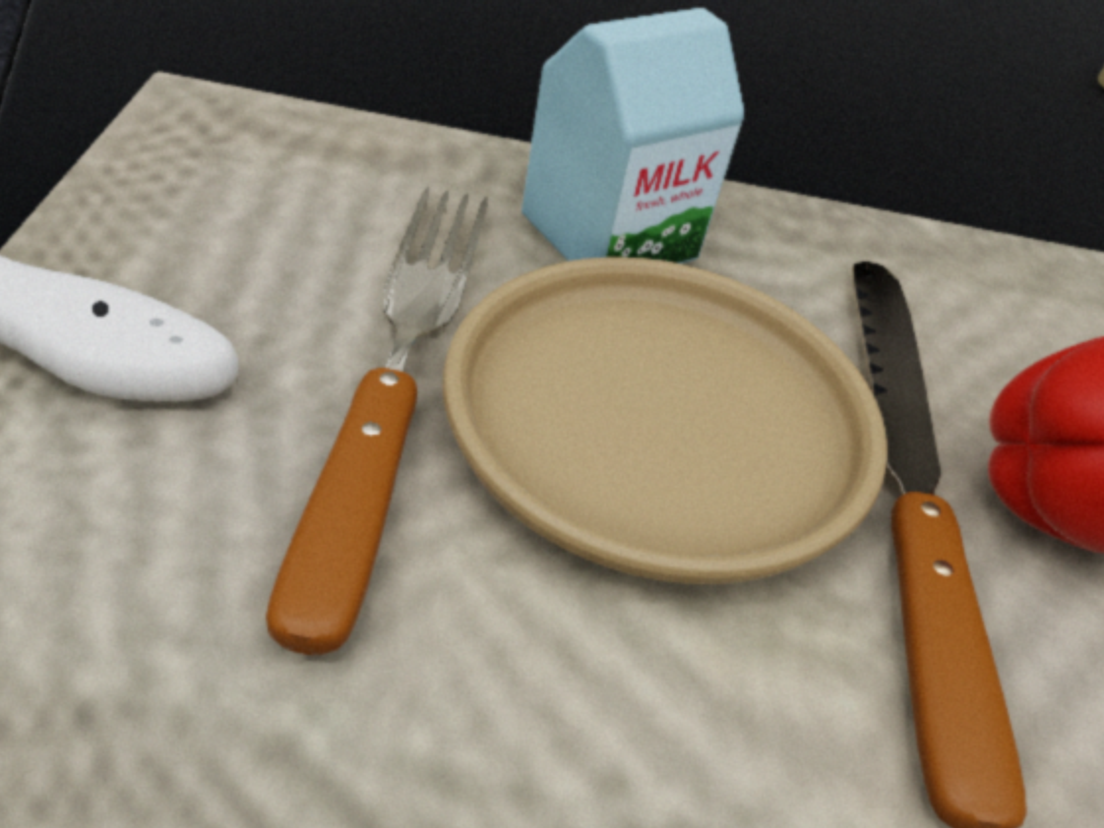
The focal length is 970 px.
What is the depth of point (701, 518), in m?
0.253
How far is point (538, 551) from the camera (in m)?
0.247
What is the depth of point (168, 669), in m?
0.213
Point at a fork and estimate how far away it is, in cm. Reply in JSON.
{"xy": [349, 526], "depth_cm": 23.2}
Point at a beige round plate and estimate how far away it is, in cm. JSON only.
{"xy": [640, 415], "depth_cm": 27.7}
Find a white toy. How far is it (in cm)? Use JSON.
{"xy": [132, 329], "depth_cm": 26.1}
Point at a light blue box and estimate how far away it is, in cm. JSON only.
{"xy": [593, 158], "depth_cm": 29.8}
